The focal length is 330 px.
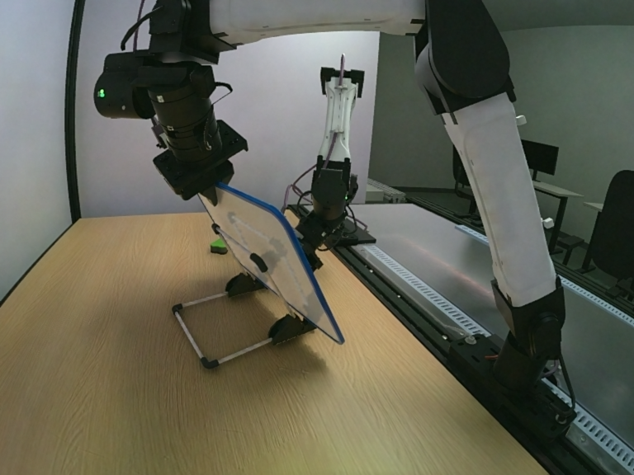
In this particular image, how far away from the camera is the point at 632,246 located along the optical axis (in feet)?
3.586

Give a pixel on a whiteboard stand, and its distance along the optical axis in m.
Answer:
(243, 283), 0.534 m

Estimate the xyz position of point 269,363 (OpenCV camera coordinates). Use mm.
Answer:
(-61, 161, 393)

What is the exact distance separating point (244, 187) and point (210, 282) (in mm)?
552

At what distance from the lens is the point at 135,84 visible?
0.825 feet

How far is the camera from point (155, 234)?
0.769m

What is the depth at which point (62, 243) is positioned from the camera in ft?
2.153

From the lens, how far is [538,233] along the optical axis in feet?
0.829

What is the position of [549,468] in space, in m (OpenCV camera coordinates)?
(0.245, 0.244, 0.220)

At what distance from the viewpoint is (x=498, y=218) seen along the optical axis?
25.5cm

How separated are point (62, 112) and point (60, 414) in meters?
0.890

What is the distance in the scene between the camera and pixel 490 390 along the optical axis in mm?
329

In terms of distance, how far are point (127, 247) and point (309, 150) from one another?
26.68 inches

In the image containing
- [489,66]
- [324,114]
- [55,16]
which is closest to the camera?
[489,66]

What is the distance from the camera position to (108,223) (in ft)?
2.671

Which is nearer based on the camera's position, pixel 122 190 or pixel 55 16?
pixel 55 16

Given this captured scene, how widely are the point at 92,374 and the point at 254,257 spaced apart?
0.860 feet

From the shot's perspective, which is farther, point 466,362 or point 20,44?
point 20,44
